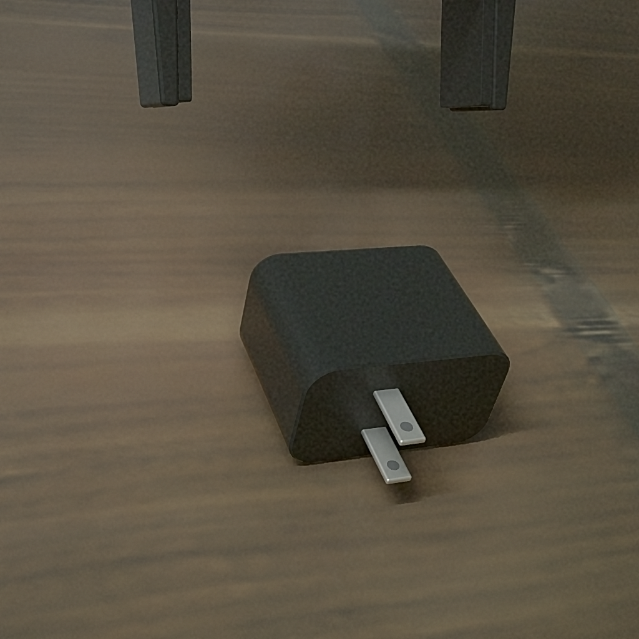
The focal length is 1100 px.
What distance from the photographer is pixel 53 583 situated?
0.222 m

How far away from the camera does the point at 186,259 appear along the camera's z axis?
31.1cm

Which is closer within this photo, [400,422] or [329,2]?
[400,422]

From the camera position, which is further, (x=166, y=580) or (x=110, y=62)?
(x=110, y=62)

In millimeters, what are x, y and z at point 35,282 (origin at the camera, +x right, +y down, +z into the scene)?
(-75, -10, 291)

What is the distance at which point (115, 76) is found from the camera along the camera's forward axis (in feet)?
1.258

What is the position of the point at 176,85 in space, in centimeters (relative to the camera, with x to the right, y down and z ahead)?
(-3.2, -5.2, 24.3)

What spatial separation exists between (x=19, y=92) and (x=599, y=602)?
0.243m

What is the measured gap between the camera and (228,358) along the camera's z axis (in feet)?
0.929

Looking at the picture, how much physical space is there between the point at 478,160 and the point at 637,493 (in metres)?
0.153

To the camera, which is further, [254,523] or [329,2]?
[329,2]

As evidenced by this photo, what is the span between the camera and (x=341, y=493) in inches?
10.05

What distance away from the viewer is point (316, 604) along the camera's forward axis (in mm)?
230

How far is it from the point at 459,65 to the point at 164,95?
0.080 m

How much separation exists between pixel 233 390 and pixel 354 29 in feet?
0.743

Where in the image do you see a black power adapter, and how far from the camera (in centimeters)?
[331,336], 24.9 centimeters

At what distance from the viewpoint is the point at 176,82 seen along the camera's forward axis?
0.243 m

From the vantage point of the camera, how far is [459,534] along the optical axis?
0.829ft
